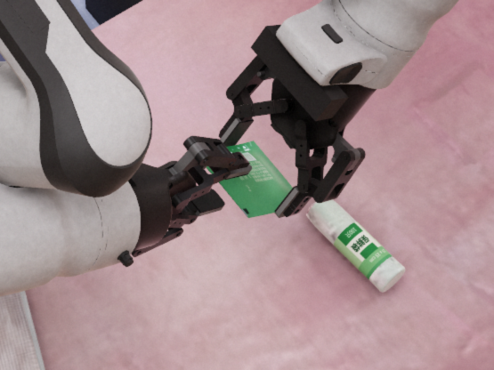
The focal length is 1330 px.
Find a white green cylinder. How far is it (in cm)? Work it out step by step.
Pixel: (376, 269)
Edge pixels: (342, 254), (366, 230)
Apparent span = √((366 - 342)² + (254 - 230)²) = 34 px
True span ≈ 3.5 cm
Distance = focal length × true span / apparent span = 1330 × 3.5 / 34 = 136.9 cm
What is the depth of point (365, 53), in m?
1.108
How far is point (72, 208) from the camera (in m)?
1.034
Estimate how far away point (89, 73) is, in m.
0.923
